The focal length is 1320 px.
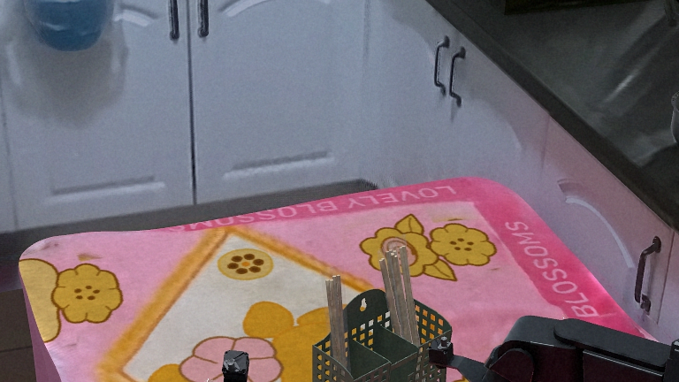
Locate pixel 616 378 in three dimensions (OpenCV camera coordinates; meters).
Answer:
(0.322, 0.217, 1.531)

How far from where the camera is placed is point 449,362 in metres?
1.679

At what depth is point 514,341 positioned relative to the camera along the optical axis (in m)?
1.590

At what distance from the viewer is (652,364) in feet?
4.921

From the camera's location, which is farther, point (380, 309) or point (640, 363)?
point (380, 309)

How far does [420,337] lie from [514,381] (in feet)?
0.797

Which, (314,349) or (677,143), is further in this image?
(677,143)

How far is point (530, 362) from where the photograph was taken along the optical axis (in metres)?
1.583

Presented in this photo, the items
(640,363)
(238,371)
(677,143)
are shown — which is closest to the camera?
(238,371)

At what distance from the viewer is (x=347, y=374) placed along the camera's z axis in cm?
166.8

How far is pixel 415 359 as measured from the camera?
1743 millimetres

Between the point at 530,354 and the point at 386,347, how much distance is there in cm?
26.1

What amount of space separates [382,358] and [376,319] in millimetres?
80

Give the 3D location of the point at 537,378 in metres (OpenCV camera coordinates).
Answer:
(0.241, 0.227, 1.599)

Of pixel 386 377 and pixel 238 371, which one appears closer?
pixel 238 371

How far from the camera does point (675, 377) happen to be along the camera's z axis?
147.4 centimetres

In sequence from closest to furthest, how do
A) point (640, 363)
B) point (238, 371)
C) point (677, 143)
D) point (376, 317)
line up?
point (238, 371) → point (640, 363) → point (376, 317) → point (677, 143)

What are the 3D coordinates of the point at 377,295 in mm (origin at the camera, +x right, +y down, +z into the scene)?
(50, 140, 1763)

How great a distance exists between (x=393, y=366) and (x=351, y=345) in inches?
2.94

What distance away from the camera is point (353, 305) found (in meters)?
1.736

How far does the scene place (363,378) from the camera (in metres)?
1.677

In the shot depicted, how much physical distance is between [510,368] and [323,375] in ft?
0.840

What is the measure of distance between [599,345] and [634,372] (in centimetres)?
5.2
